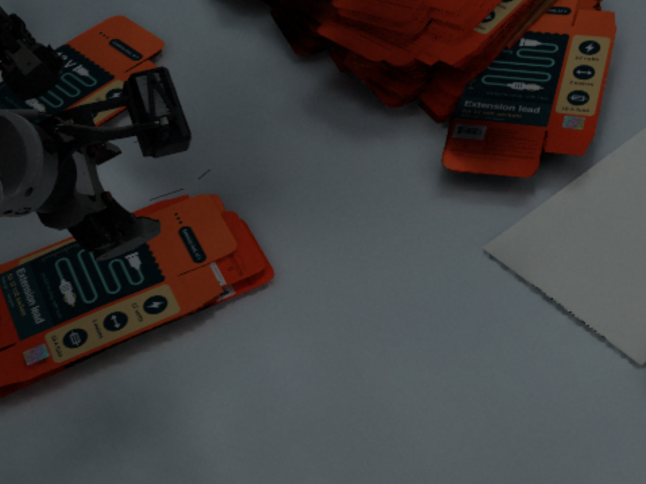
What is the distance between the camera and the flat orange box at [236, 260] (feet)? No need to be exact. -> 4
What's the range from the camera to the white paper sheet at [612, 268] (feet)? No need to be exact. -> 4
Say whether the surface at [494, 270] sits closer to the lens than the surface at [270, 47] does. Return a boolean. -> true
